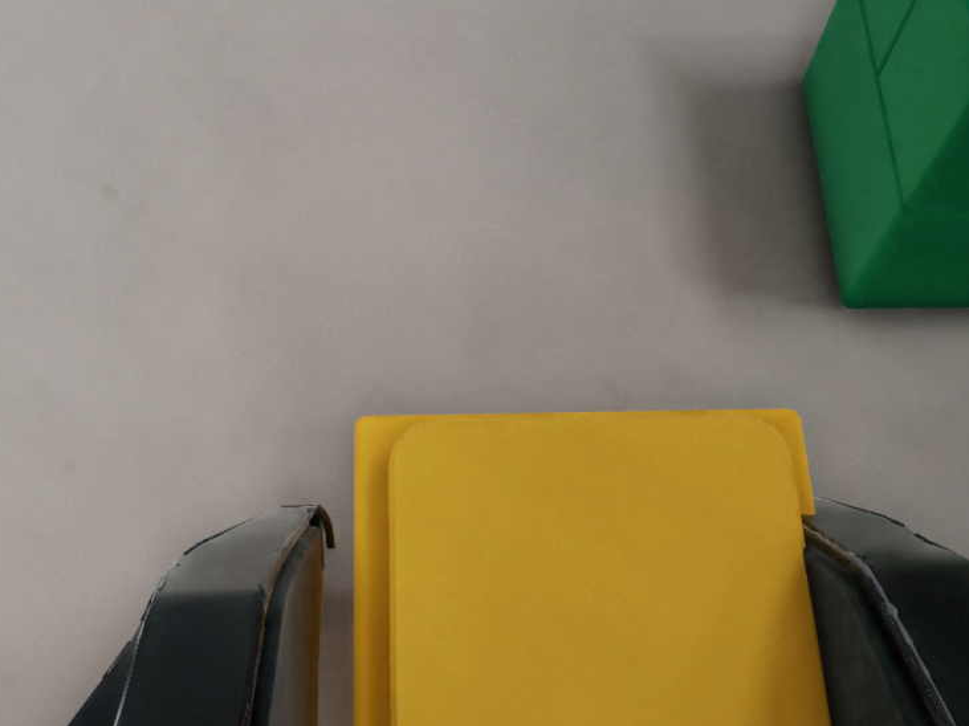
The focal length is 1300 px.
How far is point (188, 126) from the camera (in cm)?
15.0
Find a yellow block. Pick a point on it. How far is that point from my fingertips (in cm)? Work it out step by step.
Where the fingertips would meet: pixel (558, 477), depth ≈ 10.5 cm
Yellow block: pixel (585, 686), depth ≈ 7.9 cm
Ahead = object depth - fingertip depth = 7.9 - 10.5 = -2.6 cm
Right of the fingertips ≈ -0.1 cm
Down from the fingertips ≈ 1.2 cm
Total distance = sqrt(ahead^2 + right^2 + down^2) = sqrt((-2.6)^2 + (-0.1)^2 + 1.2^2) = 2.9 cm
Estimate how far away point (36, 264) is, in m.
0.143
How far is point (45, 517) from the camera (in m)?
0.130
